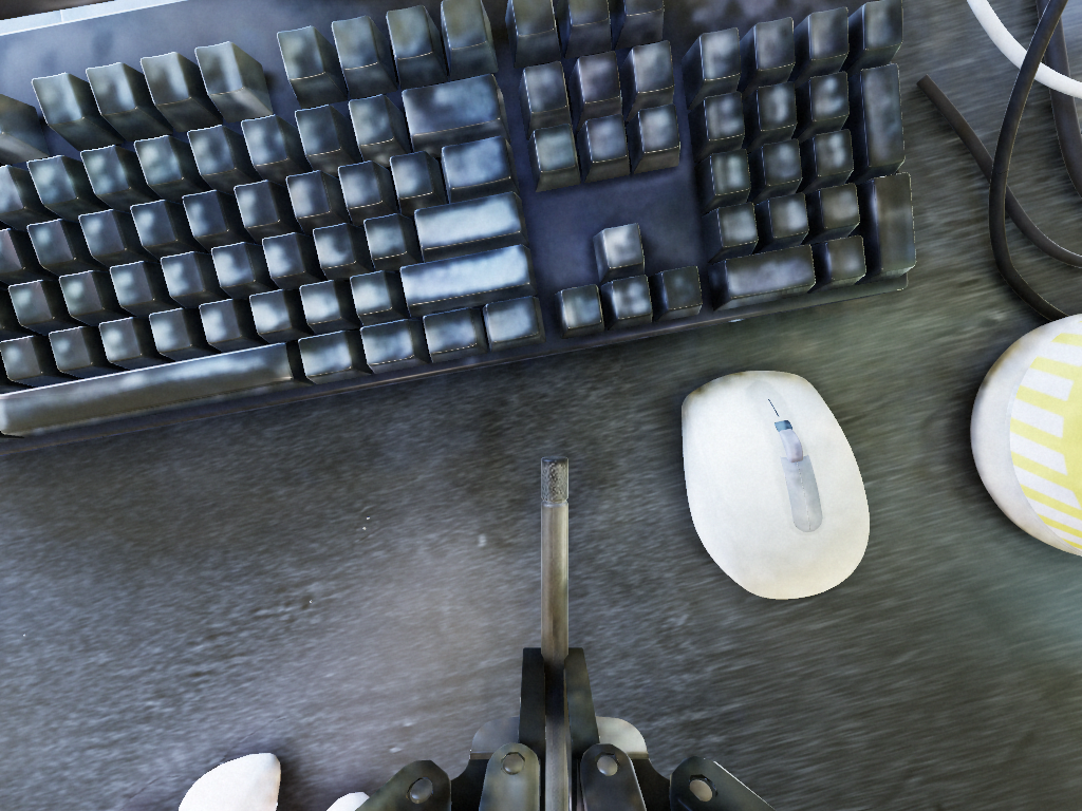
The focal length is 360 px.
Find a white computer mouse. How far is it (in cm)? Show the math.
Position in the image: (745, 508)
Edges: (745, 371), (801, 597)
Span in pixels = sqrt((801 - 745)^2 + (597 - 371)^2) = 233 px
True span ≈ 9.1 cm
Depth = focal length * true span / span in pixels = 360 * 9.1 / 233 = 14.1 cm
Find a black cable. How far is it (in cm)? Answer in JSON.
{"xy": [1043, 34], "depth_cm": 12.7}
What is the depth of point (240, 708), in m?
0.168
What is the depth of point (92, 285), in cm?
13.3
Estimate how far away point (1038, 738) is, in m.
0.164
